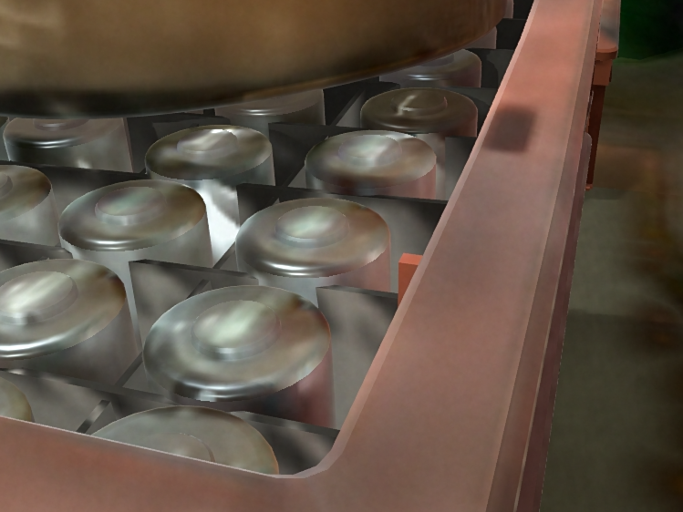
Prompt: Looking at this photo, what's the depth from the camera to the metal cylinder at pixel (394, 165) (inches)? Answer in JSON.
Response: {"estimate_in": 8.1}

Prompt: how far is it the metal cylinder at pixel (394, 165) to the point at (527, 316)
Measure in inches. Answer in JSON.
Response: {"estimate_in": 4.9}

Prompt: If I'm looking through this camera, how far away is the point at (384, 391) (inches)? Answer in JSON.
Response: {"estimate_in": 2.9}

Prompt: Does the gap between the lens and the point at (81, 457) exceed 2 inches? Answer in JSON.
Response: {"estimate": true}

